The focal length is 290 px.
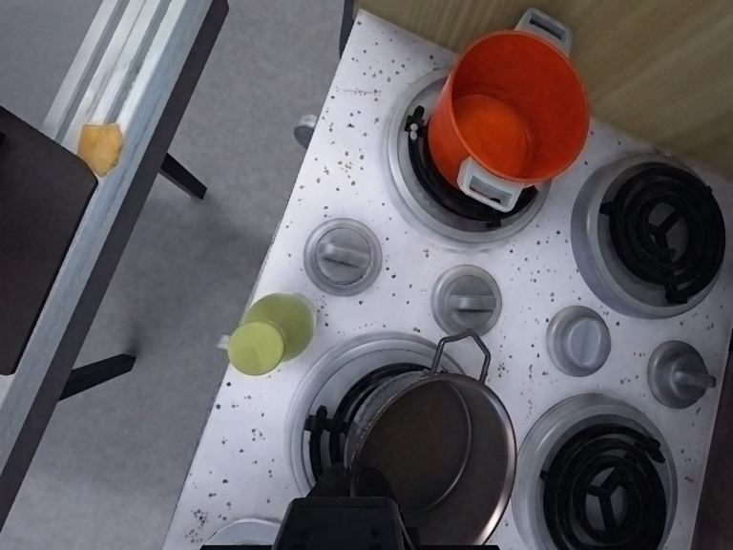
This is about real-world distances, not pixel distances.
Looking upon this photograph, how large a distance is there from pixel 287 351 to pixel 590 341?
0.708 feet

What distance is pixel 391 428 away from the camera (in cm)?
16.7

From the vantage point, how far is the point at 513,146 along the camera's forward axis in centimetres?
19.9

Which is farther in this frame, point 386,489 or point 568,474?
point 568,474

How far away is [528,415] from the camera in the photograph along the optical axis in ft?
0.704

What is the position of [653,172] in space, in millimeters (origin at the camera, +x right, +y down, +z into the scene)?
(219, -78, 220)

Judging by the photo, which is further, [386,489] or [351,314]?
[351,314]

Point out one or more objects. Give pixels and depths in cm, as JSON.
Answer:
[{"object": "orange-red pot", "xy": [510, 126], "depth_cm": 20.0}, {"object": "stove knob", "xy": [341, 258], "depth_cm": 17.9}]

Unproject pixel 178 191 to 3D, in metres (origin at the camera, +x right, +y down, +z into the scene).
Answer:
(-0.489, -0.217, 0.749)

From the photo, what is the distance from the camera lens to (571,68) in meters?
0.163

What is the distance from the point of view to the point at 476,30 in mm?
199

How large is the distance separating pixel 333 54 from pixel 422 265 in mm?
895

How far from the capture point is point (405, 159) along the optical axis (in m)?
0.202

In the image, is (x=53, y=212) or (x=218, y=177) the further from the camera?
(x=218, y=177)

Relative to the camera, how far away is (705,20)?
0.511 feet

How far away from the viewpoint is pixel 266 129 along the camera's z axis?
79.2 centimetres

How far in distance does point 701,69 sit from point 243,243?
79.6 cm

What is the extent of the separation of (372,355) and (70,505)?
981mm
